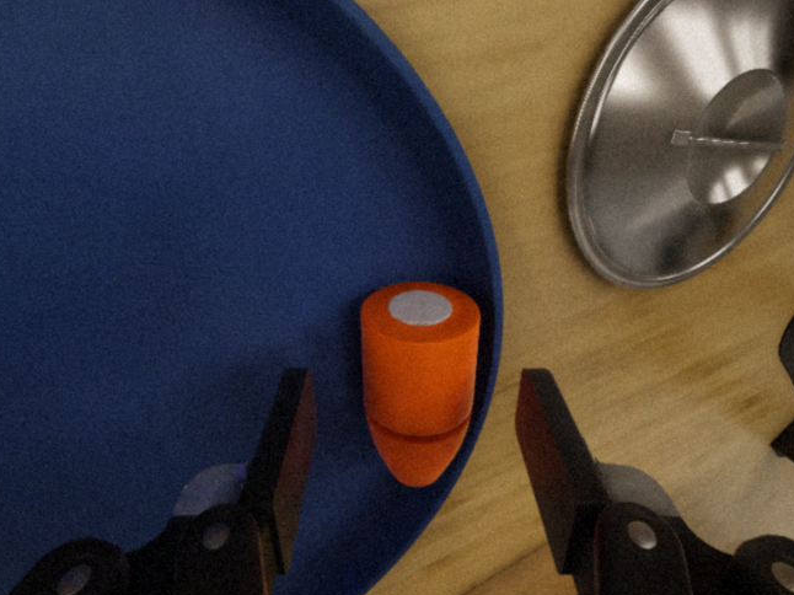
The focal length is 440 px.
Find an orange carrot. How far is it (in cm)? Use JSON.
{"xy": [407, 353], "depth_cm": 10.7}
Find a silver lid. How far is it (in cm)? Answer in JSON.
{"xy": [656, 207], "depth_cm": 15.0}
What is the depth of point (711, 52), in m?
0.133
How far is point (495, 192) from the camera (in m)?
0.139
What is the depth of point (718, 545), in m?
0.336
